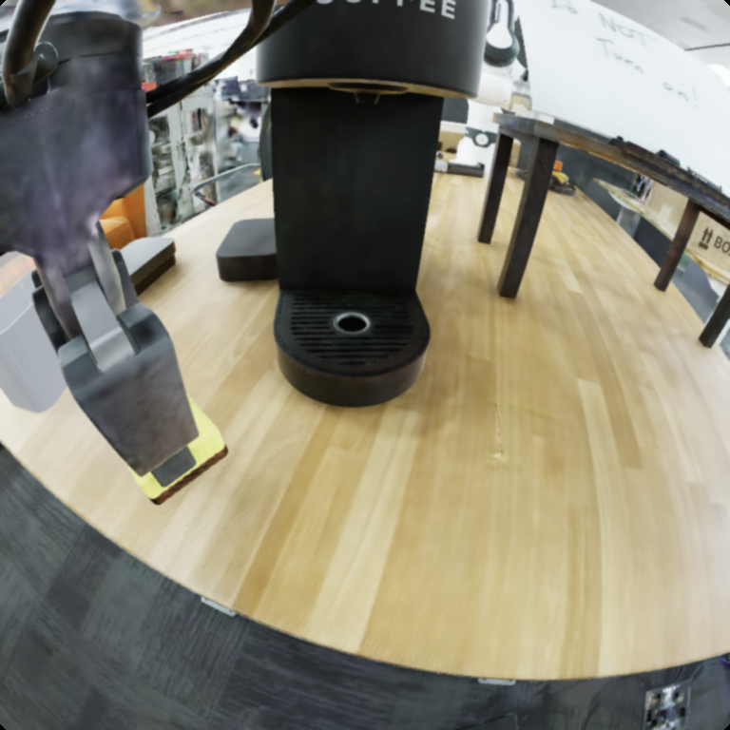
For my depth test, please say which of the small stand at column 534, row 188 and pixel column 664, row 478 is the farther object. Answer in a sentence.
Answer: I'd go with the small stand at column 534, row 188.
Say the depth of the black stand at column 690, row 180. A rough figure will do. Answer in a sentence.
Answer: Its depth is about 21cm.
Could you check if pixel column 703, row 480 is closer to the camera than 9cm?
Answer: no
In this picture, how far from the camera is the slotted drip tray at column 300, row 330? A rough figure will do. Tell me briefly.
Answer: 25cm, roughly.
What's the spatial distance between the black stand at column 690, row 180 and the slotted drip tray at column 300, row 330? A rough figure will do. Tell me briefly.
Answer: Somewhere around 41cm.
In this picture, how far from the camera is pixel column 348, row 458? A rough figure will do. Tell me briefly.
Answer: About 21cm from the camera.
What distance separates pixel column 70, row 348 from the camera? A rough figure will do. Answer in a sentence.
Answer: I'd estimate 6cm.
